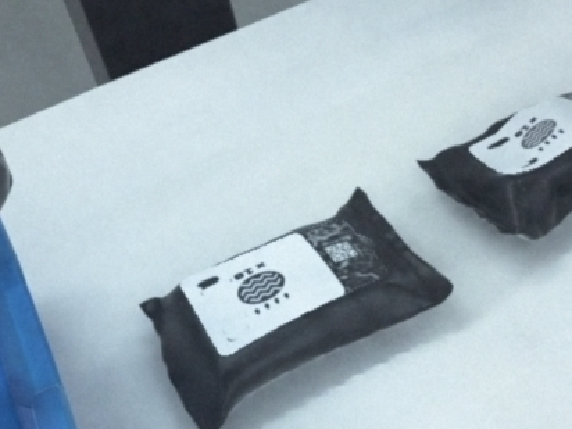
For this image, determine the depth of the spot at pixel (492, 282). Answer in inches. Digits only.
21.1
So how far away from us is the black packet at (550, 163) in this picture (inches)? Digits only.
21.1
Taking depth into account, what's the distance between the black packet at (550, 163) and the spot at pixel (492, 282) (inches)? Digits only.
2.6
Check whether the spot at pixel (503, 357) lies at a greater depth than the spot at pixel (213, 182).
No.
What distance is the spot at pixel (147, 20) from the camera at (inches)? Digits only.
43.9
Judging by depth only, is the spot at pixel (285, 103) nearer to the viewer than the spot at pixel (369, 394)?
No.
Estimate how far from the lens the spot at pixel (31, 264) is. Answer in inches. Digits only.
24.2
